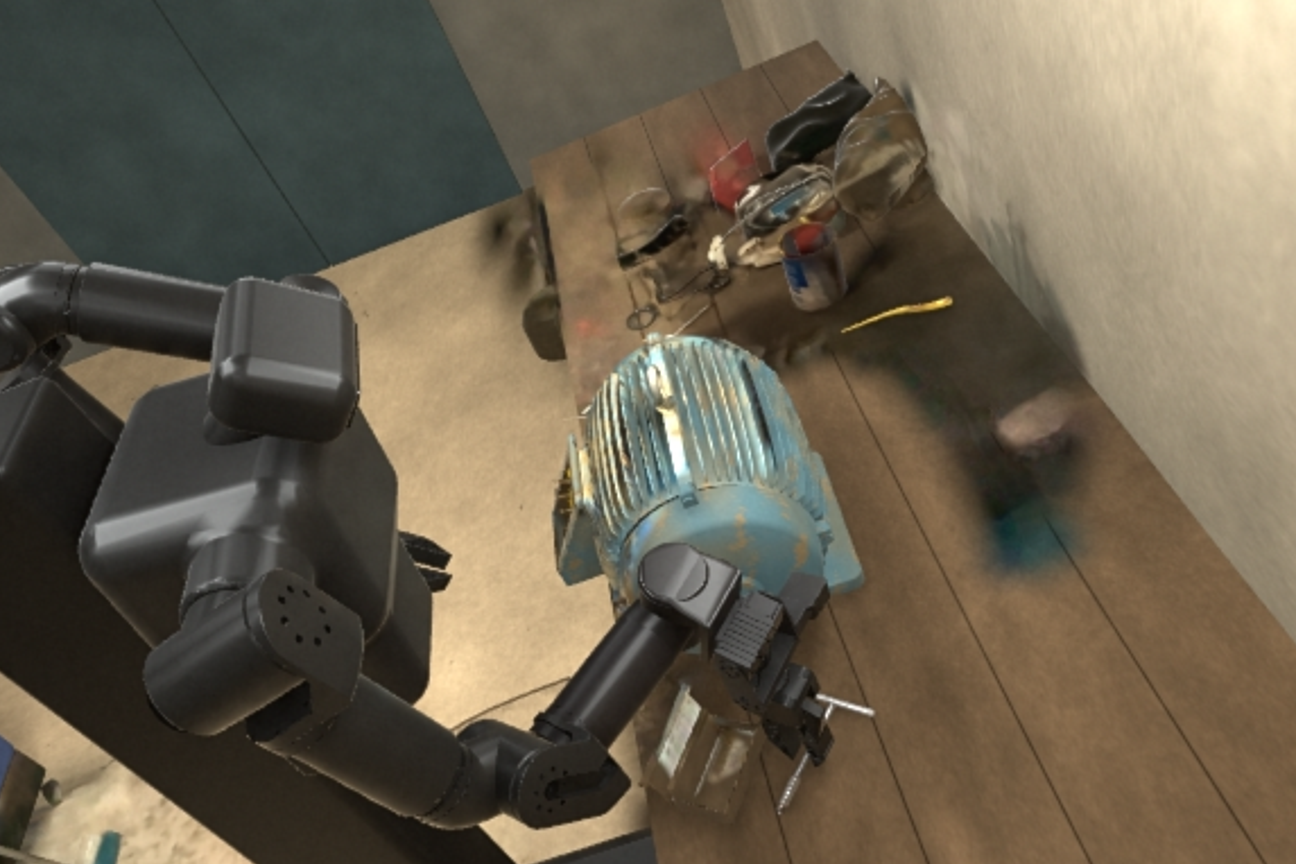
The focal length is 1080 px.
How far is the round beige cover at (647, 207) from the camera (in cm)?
232.0
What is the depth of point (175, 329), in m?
1.125
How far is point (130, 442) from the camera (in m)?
0.999
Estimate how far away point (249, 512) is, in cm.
90.2
